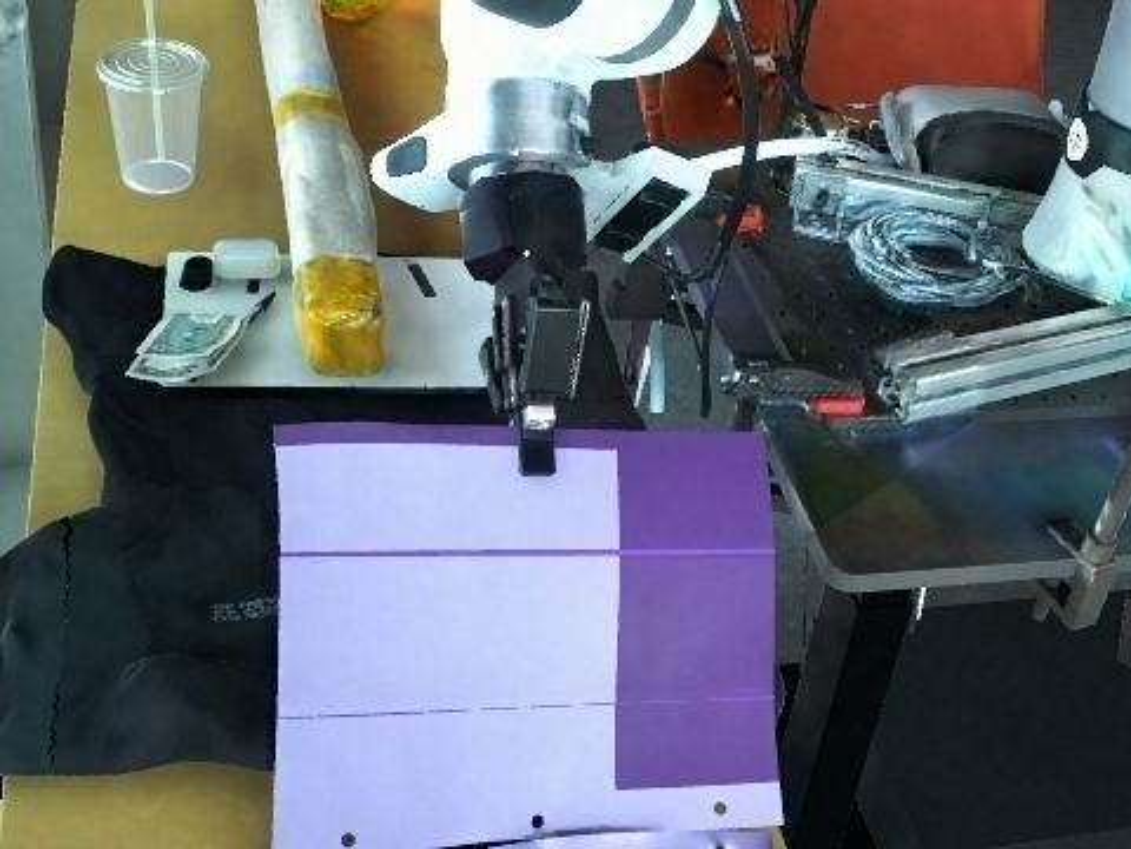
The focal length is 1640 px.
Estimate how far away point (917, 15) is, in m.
2.45
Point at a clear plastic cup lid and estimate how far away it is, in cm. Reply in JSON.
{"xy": [114, 67], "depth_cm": 143.8}
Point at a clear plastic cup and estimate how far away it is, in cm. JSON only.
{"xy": [166, 137], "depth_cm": 146.1}
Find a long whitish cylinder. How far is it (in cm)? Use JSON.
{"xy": [354, 319], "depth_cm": 126.1}
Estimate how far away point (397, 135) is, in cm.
166.6
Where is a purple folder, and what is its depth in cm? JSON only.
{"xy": [571, 630], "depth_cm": 95.2}
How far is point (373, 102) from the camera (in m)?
1.71
